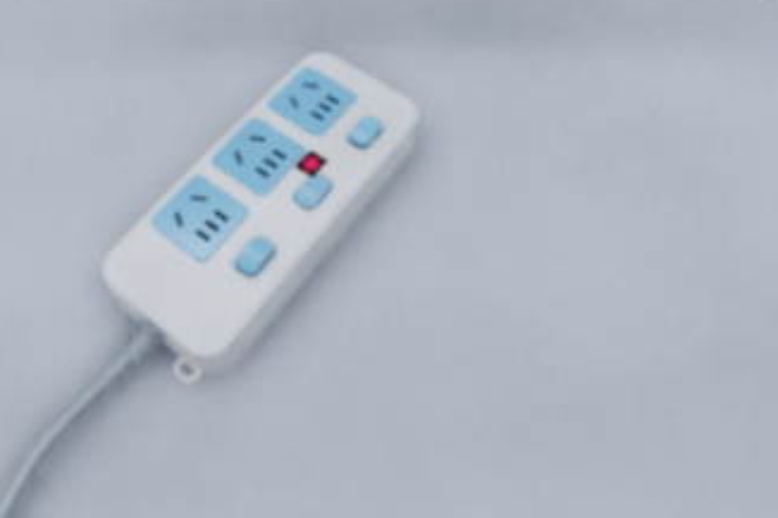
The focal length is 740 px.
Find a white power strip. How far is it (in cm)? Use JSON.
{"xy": [266, 165], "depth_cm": 33.8}
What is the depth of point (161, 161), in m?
0.362
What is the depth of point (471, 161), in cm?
39.6
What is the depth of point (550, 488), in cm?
30.1
